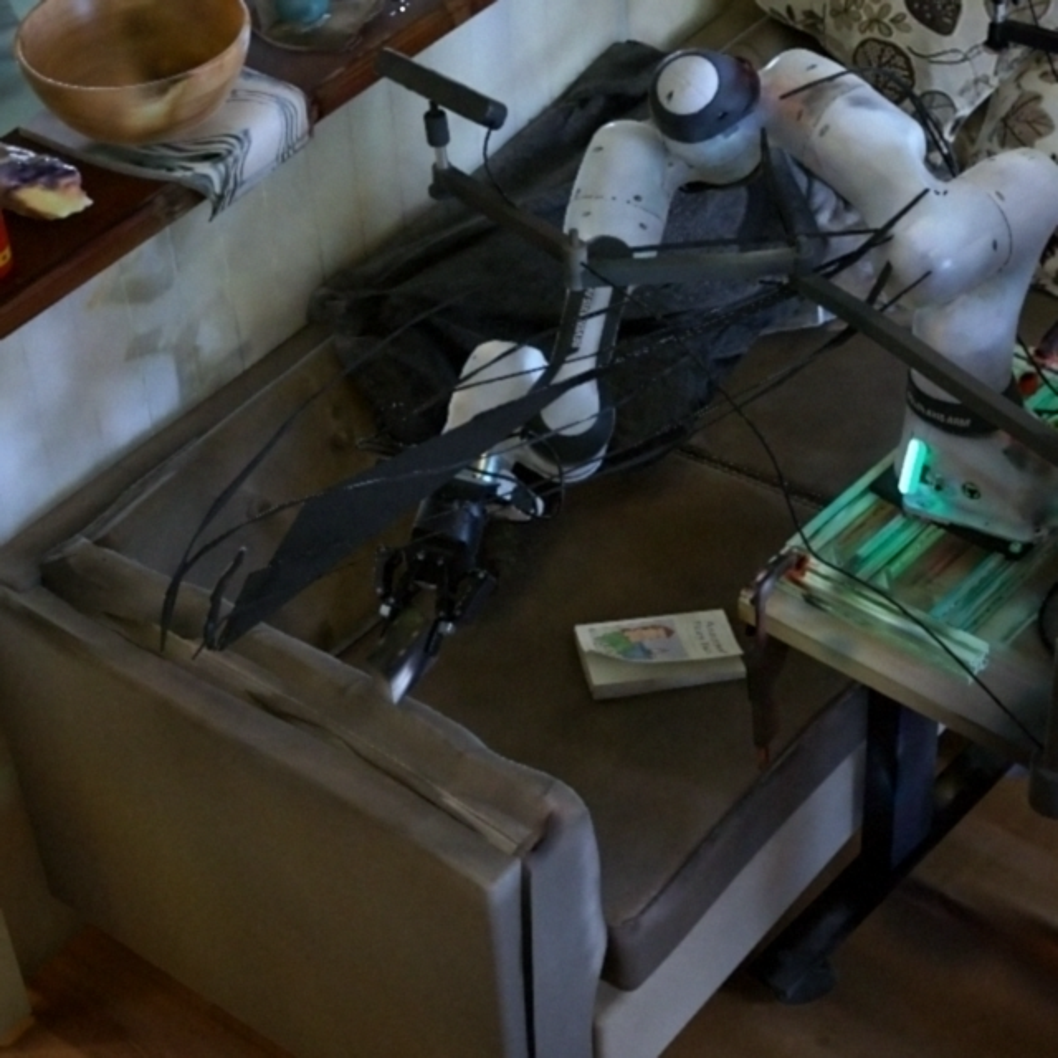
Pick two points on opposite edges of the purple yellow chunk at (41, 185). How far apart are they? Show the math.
Actual span ≈ 7.2 cm
Edge pixels: (33, 217), (50, 157)
Apparent span = √((50 - 33)² + (217 - 157)²) = 62 px
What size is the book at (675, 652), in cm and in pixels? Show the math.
Actual span ≈ 20.0 cm
Edge pixels: (582, 663), (738, 645)
Apparent span = √((738 - 582)² + (663 - 645)²) = 157 px
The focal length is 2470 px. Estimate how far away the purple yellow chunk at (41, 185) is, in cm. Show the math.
Depth = focal length × actual span / apparent span = 2470 × 7.2 / 62 = 286.8 cm
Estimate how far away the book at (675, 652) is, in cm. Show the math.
Depth = focal length × actual span / apparent span = 2470 × 20.0 / 157 = 314.6 cm
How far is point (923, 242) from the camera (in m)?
2.547
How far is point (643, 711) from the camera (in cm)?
303.9
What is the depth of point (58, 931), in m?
3.373
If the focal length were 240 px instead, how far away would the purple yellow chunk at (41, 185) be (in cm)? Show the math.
Depth = focal length × actual span / apparent span = 240 × 7.2 / 62 = 27.9 cm
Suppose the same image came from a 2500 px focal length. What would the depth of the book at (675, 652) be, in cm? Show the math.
Depth = focal length × actual span / apparent span = 2500 × 20.0 / 157 = 318.5 cm
